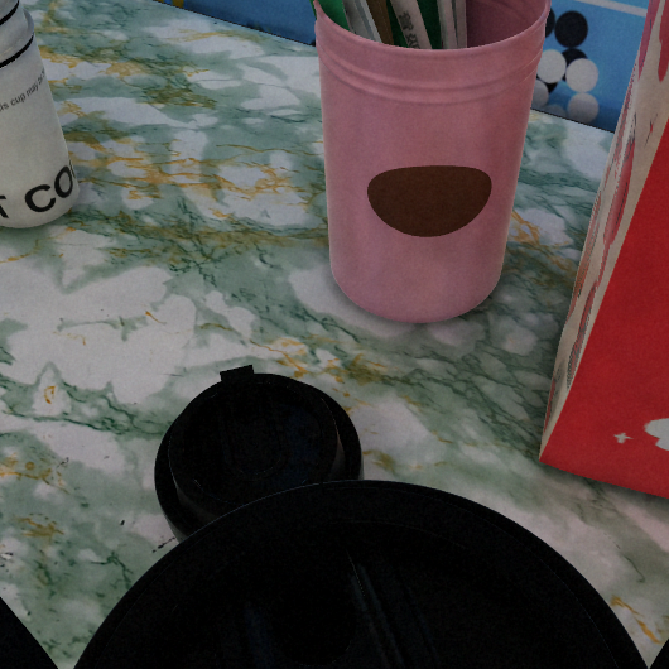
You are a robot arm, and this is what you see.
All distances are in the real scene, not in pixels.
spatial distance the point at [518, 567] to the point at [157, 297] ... 35.9 centimetres.
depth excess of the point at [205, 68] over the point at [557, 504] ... 28.2 centimetres.
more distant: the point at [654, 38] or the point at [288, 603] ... The point at [654, 38].
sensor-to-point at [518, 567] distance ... 8.8 centimetres.
